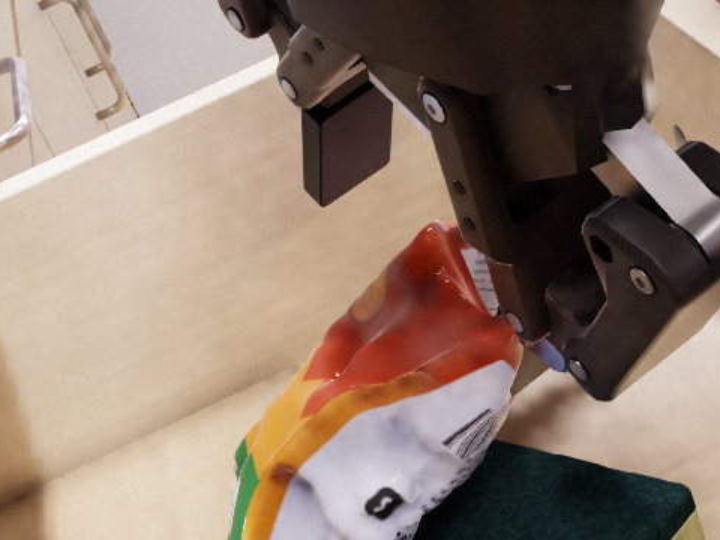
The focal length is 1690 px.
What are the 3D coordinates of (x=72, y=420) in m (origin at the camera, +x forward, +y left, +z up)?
(0.509, 0.086, -0.045)

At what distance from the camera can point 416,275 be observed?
370mm

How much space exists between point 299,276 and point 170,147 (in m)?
0.057

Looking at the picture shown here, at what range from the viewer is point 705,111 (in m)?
0.411

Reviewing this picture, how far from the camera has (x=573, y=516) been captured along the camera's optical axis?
14.98 inches

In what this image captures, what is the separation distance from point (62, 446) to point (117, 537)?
0.047m

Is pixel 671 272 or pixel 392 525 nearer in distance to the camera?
pixel 671 272

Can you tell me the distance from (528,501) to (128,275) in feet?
0.513

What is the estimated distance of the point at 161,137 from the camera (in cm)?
47.8

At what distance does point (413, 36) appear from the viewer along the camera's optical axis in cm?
26.2

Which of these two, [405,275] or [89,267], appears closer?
[405,275]

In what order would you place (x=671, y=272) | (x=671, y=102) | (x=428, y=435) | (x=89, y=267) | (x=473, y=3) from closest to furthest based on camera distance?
1. (x=473, y=3)
2. (x=671, y=272)
3. (x=428, y=435)
4. (x=671, y=102)
5. (x=89, y=267)

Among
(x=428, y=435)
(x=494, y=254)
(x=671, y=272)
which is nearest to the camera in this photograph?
(x=671, y=272)

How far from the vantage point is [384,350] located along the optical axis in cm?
36.6

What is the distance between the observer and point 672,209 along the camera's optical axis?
0.282m

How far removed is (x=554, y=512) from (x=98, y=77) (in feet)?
4.155

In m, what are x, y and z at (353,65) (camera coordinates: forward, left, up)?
(0.340, 0.001, 0.041)

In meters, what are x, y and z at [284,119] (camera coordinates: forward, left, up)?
(0.484, 0.022, 0.043)

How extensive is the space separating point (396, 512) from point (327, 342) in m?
0.042

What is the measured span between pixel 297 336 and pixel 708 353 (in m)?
0.132

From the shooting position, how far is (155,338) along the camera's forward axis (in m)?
0.503

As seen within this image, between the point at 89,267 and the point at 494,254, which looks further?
the point at 89,267

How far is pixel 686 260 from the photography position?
27.7cm
